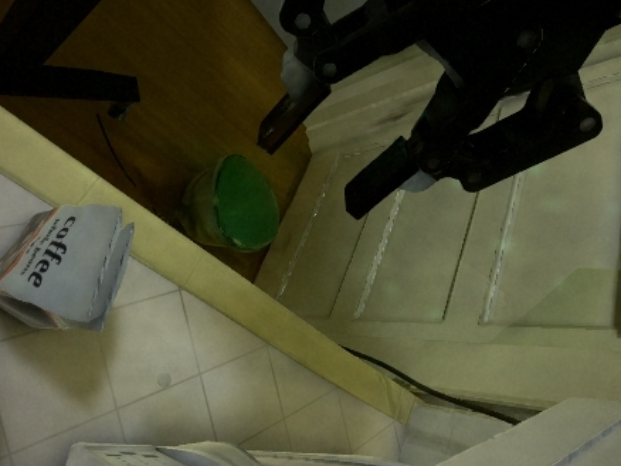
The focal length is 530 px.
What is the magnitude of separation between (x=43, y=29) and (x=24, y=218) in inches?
23.76

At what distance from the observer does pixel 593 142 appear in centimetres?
117.2

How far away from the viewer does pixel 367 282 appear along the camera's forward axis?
1418mm

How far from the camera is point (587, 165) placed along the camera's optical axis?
114.7cm

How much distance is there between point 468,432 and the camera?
0.831m

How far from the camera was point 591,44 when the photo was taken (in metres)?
0.189

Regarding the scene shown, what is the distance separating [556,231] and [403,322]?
397 mm

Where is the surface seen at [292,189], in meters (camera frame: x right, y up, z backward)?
(-0.066, 0.165, -2.001)

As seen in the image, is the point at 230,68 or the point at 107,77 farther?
the point at 230,68

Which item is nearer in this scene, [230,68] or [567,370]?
[567,370]

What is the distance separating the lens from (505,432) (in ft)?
1.596

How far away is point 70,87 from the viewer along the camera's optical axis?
1348 millimetres

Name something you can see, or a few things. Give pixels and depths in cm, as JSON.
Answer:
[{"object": "coffee bag", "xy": [77, 266], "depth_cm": 43.6}, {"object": "bin", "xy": [209, 211], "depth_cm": 153.2}]

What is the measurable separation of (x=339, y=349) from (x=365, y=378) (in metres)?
0.079

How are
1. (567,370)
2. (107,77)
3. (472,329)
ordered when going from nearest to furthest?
1. (567,370)
2. (472,329)
3. (107,77)

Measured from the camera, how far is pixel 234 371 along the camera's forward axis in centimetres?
69.8

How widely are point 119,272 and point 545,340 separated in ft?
2.705

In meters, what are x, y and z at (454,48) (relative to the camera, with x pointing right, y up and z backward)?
(0.052, 0.066, -0.189)
